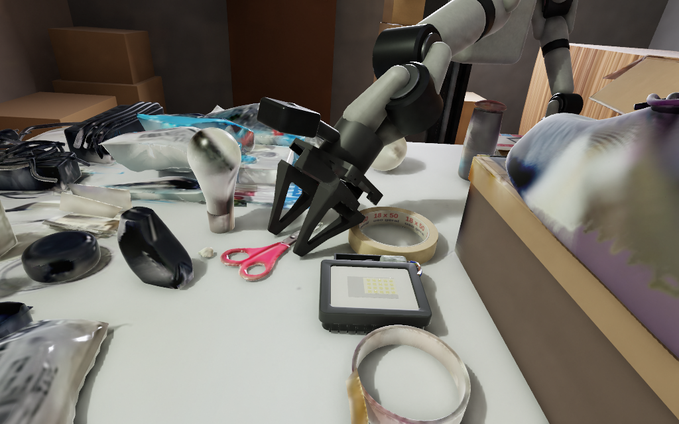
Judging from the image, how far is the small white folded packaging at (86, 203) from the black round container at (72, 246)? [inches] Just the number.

3.4

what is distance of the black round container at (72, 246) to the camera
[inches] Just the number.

13.2

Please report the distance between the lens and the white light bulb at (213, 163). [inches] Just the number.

14.2

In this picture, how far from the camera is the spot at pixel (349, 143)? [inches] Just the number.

14.7

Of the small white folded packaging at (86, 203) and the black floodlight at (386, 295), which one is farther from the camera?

small white folded packaging

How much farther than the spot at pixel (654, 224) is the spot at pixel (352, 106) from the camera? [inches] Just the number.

8.4

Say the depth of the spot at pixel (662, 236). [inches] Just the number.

6.4

